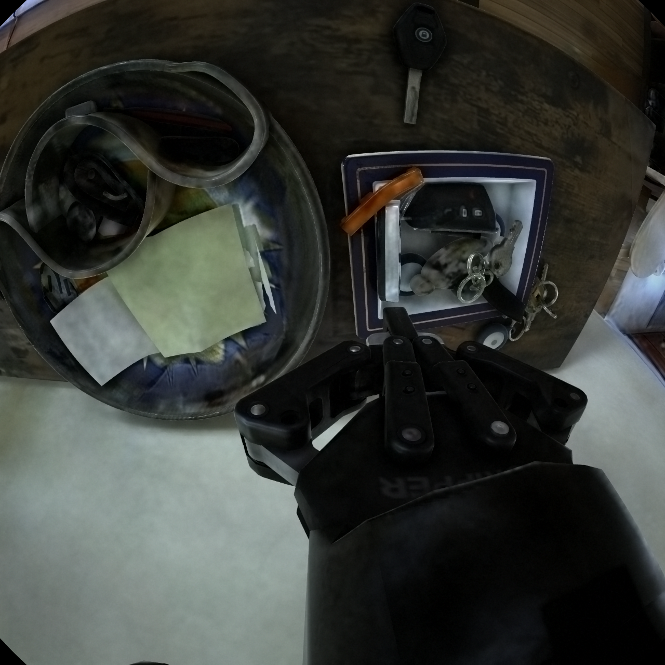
The pale yellow paper note seen at <214, 293> sits 21.5 cm from the camera.
Seen from the camera, the spot at <239, 50> lies at a depth of 13.0 cm.
For the spot at <141, 385> versus the spot at <468, 205>, the deeper object is the spot at <141, 385>.
